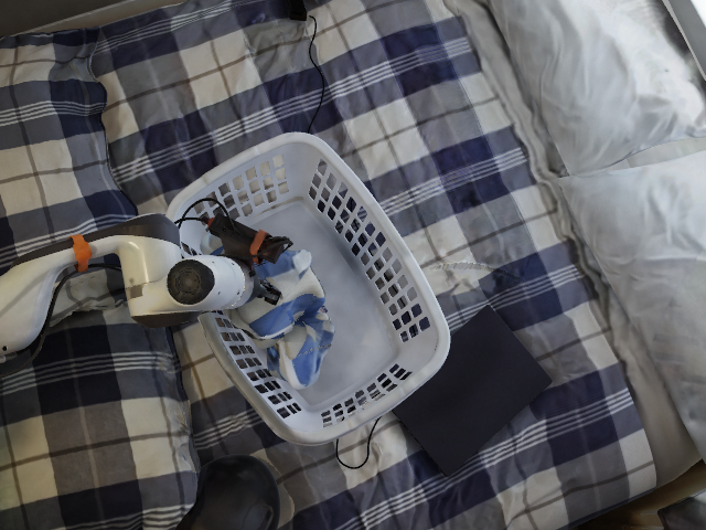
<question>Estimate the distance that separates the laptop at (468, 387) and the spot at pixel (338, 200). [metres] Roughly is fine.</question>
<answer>0.5 metres</answer>
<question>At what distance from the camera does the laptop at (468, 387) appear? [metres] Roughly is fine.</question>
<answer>1.9 metres</answer>
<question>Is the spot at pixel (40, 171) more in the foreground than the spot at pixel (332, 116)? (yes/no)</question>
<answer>yes</answer>
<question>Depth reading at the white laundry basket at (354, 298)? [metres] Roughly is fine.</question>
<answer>1.9 metres</answer>
